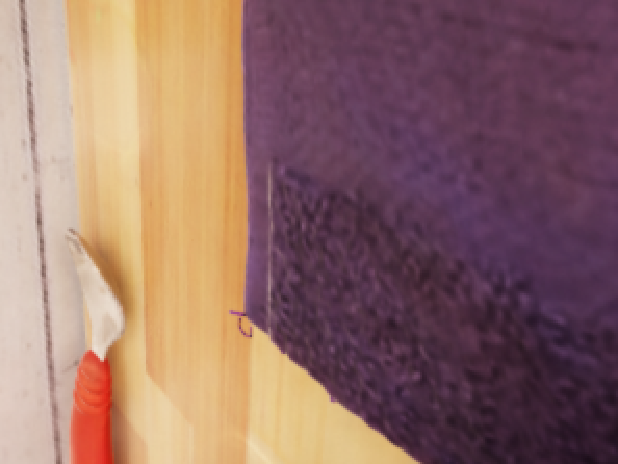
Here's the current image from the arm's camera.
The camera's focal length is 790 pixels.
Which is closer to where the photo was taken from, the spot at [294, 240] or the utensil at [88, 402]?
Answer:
the spot at [294, 240]
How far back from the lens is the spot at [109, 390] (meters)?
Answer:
0.279 m
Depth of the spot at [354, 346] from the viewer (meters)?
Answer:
0.136 m
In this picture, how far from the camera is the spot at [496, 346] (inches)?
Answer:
4.2 in
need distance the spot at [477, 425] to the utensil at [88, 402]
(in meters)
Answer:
0.195 m
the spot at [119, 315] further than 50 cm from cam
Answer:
no
